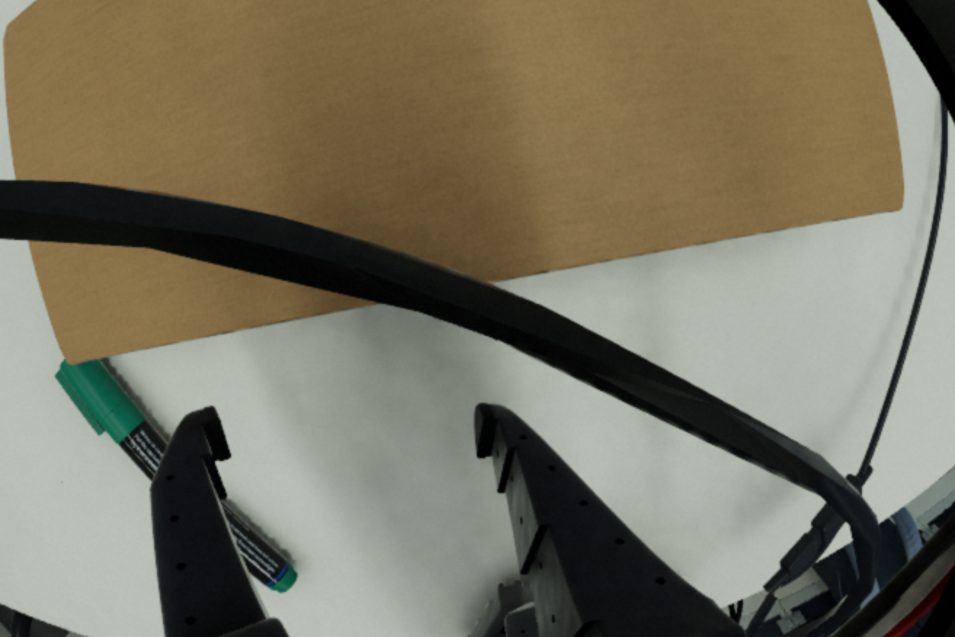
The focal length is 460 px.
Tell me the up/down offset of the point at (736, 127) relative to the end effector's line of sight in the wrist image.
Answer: up by 6.7 centimeters
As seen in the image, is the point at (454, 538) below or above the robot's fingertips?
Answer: below
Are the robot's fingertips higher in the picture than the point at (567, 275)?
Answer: no
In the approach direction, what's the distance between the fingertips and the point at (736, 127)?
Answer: 0.6 centimeters
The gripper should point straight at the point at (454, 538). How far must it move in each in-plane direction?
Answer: right by 1.4 centimeters, down by 9.3 centimeters
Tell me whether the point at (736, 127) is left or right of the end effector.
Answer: right
